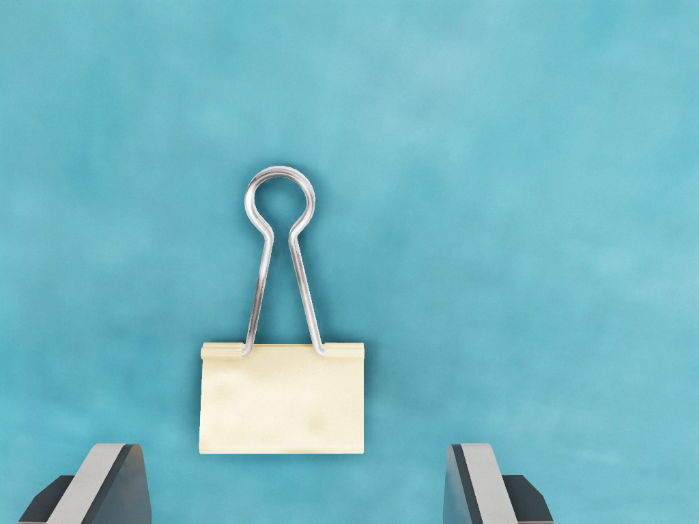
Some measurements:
Judging from the image, how far is the pale yellow binder clip near (285, 400) from the spot at (666, 442)? (Unit: cm) No need to be exact. Format: JSON
Answer: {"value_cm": 9}
Judging from the image, how far is the spot at (195, 155) from the spot at (622, 45)? (Unit: cm) No need to be exact. Format: JSON
Answer: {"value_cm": 8}
Judging from the image, how far is the spot at (46, 236) from the spot at (51, 417)? (Unit: cm) No need to be exact. Format: JSON
Answer: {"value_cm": 4}
Judging from the image, how far is the spot at (544, 510) from the spot at (622, 177)? (Unit: cm) No need to be exact. Format: JSON
Answer: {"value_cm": 6}
is the spot at (544, 510) nearer to camera compared to the pale yellow binder clip near (285, 400)
Format: JSON
Answer: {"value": true}
How far is the spot at (622, 45) from me, looking through this camera? (Unit: cm) No need to be exact. Format: JSON
Answer: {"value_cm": 11}
